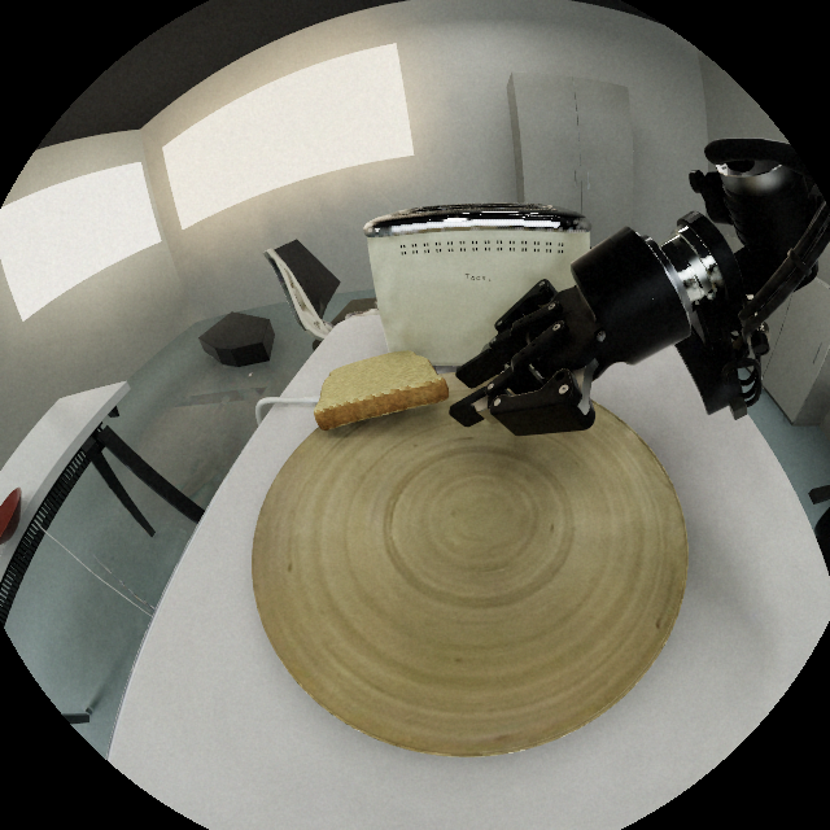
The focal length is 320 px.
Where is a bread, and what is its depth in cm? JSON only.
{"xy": [405, 371], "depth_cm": 27.8}
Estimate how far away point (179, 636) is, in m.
0.150
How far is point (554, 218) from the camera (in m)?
0.228
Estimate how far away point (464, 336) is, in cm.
32.7
